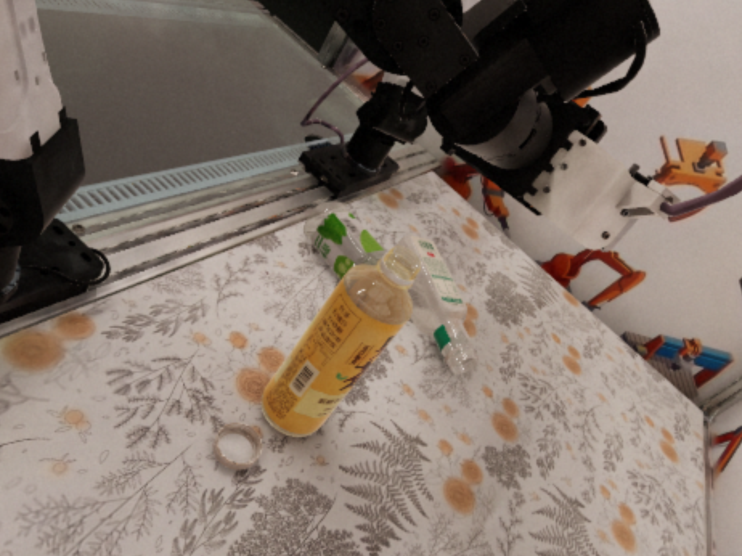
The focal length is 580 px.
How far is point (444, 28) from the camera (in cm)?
28.9
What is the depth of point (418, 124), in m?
0.861
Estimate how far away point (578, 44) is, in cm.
30.5
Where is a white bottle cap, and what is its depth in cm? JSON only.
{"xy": [232, 445], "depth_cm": 49.2}
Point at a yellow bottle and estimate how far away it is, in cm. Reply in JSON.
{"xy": [325, 363], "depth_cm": 46.9}
